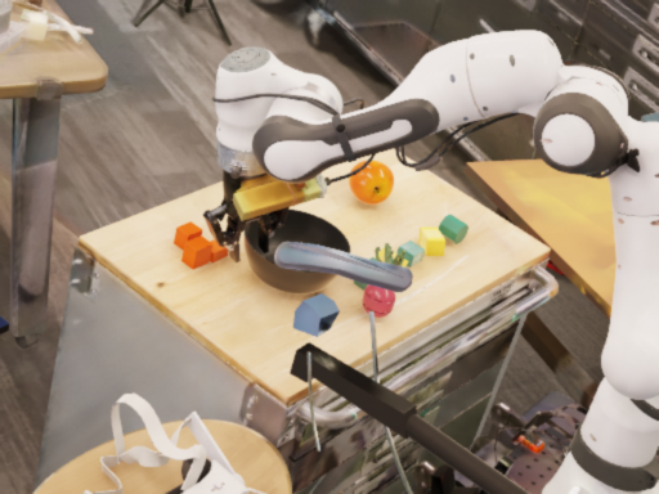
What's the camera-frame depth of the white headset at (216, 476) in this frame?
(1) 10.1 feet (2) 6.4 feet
2
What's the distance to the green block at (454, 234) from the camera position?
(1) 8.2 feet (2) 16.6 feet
1
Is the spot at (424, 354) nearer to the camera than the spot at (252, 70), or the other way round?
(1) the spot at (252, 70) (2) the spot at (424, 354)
1
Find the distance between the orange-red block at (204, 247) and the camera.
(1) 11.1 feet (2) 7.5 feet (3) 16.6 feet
2
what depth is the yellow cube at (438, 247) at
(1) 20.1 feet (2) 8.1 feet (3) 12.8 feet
2
